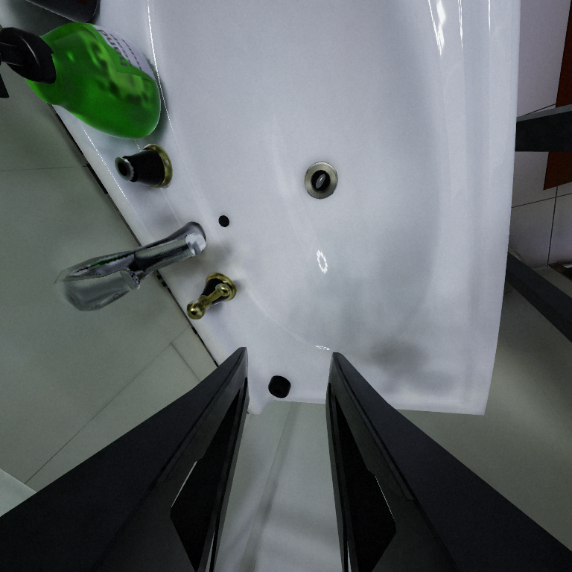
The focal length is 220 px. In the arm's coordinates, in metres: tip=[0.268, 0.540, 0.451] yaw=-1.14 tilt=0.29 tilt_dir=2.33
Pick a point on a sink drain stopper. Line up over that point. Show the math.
Sink drain stopper: at (320, 174)
Going straight down, the gripper lands at: (351, 199)
Error right in the image ≈ -0.064 m
Error up in the image ≈ 0.038 m
Image right, in the arm's axes = (cos(yaw), sin(yaw)) = (cos(-1.14), sin(-1.14)) = (0.418, -0.909)
Image up, in the arm's axes = (-sin(yaw), cos(yaw)) = (0.909, 0.418)
Move = error right × image right + error up × image up = -0.064 × (0.418, -0.909) + 0.038 × (0.909, 0.418) = (0.008, 0.074) m
New position = tip + move = (0.268, 0.540) + (0.008, 0.074) = (0.276, 0.614) m
Distance to move = √(0.008² + 0.074²) = 0.074 m
Lined up before moving (within 0.02 m)? 0.074 ≥ 0.02, so no
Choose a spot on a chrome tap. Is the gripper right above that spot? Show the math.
Chrome tap: at (126, 275)
Going straight down, the gripper lands at: (351, 199)
Error right in the image ≈ -0.151 m
Error up in the image ≈ -0.013 m
Image right, in the arm's axes = (cos(yaw), sin(yaw)) = (cos(-1.14), sin(-1.14)) = (0.418, -0.909)
Image up, in the arm's axes = (-sin(yaw), cos(yaw)) = (0.909, 0.418)
Move = error right × image right + error up × image up = -0.151 × (0.418, -0.909) + (-0.013) × (0.909, 0.418) = (-0.075, 0.132) m
New position = tip + move = (0.268, 0.540) + (-0.075, 0.132) = (0.193, 0.672) m
Distance to move = √((-0.075)² + 0.132²) = 0.152 m
Lined up (within 0.02 m)? 0.152 ≥ 0.02, so no
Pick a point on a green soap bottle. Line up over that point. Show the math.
Green soap bottle: at (109, 97)
Going straight down, the gripper lands at: (351, 199)
Error right in the image ≈ -0.269 m
Error up in the image ≈ 0.118 m
Image right, in the arm's axes = (cos(yaw), sin(yaw)) = (cos(-1.14), sin(-1.14)) = (0.418, -0.909)
Image up, in the arm's axes = (-sin(yaw), cos(yaw)) = (0.909, 0.418)
Move = error right × image right + error up × image up = -0.269 × (0.418, -0.909) + 0.118 × (0.909, 0.418) = (-0.005, 0.294) m
New position = tip + move = (0.268, 0.540) + (-0.005, 0.294) = (0.263, 0.834) m
Distance to move = √((-0.005)² + 0.294²) = 0.294 m
Lined up before moving (within 0.02 m)? 0.294 ≥ 0.02, so no
